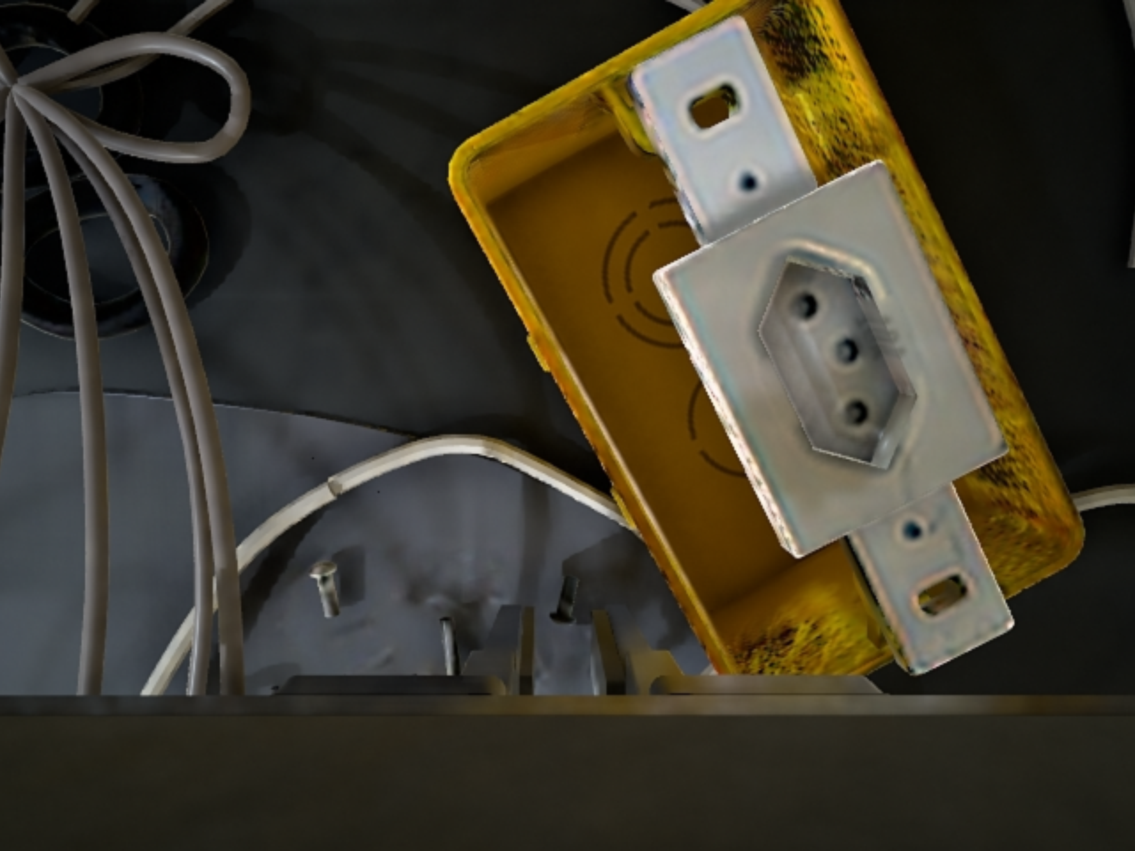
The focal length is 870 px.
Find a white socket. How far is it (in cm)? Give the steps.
Pixel: (843, 291)
Edge pixels: (682, 42), (973, 647)
Apparent span = sqrt((973 - 682)**2 + (647 - 42)**2) = 671 px
Physical span ~ 10.5 cm
Depth = focal length * physical span / apparent span = 870 * 10.5 / 671 = 13.6 cm
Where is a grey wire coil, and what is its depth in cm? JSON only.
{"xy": [71, 128], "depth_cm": 14.3}
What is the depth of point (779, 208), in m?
0.130
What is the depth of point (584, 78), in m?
0.130
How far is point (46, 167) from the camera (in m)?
0.143
